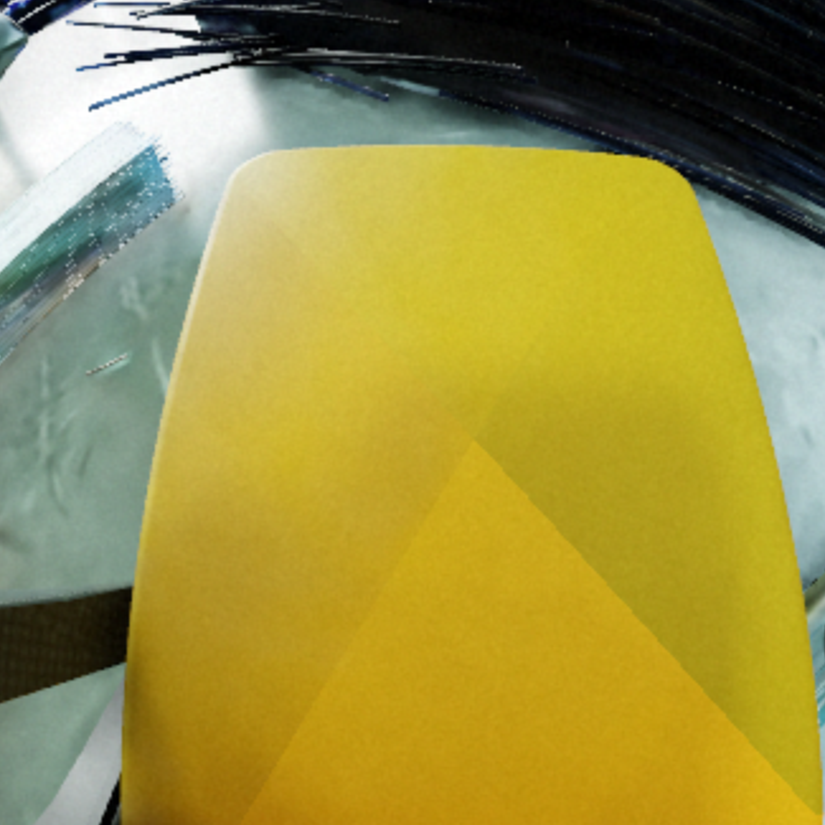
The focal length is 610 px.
What's the depth to the bundle thin black strands seen at (676, 54)? Give it in mm.
162
What's the depth to the spot at (24, 755)? Give it in mm.
103
What's the depth to the spot at (473, 326)? Give it in mm.
78
Work out how far left or right the bundle thin black strands seen at (676, 54) is from the claw. Give it in mm.
right by 61
The spot at (473, 326): lateral and vertical shift needed to align the TCP? Give it in mm.
left by 7 / up by 40
In the gripper's camera frame: up or down to point at the bundle thin black strands seen at (676, 54)?
up
gripper has to go left to reach the spot at (24, 755)? (Y/N)
Y
Am I supposed to move up or down in my camera frame to point at the spot at (24, 755)?
down
